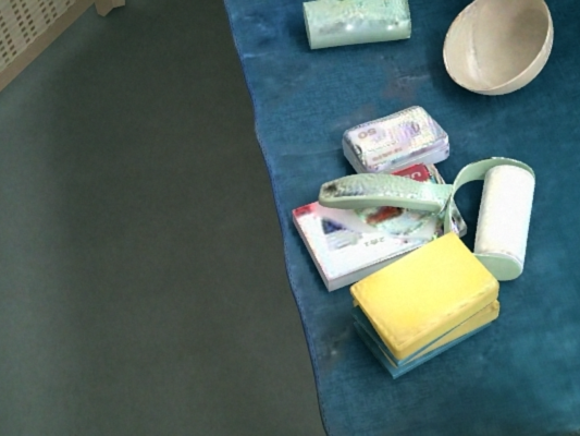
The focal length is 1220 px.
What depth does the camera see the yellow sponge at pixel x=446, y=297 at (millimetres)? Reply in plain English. Looking through the camera, the yellow sponge at pixel x=446, y=297 is about 998 millimetres away.
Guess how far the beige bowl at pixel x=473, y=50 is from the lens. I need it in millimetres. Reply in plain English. Looking through the camera, the beige bowl at pixel x=473, y=50 is about 1232 millimetres away.
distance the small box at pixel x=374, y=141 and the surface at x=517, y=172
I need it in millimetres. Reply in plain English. The distance from the small box at pixel x=374, y=141 to the surface at x=517, y=172 is 138 millimetres.
